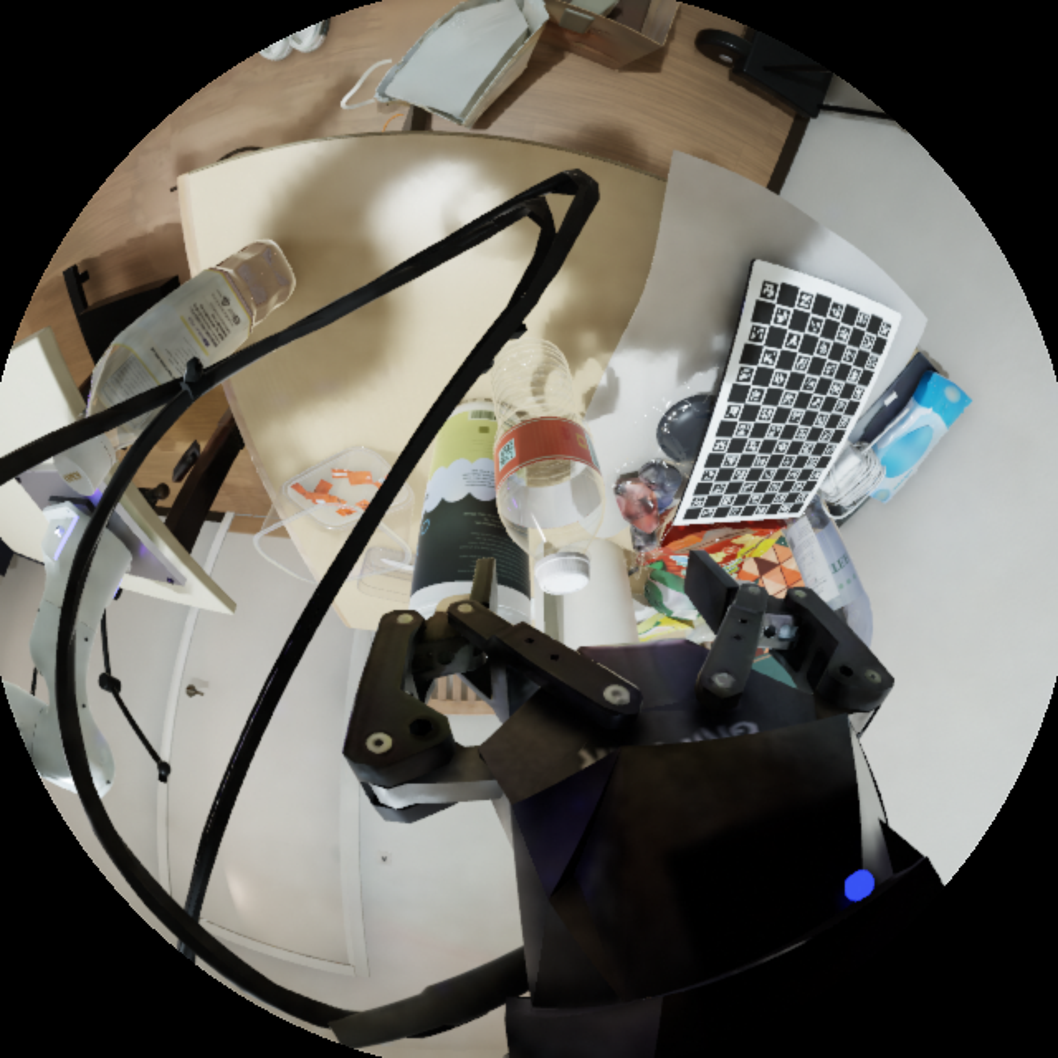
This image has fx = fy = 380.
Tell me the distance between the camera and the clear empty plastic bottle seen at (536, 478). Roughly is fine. 8 in.
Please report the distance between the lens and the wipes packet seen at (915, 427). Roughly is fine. 11 in.
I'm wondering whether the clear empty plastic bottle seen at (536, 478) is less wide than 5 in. Yes.
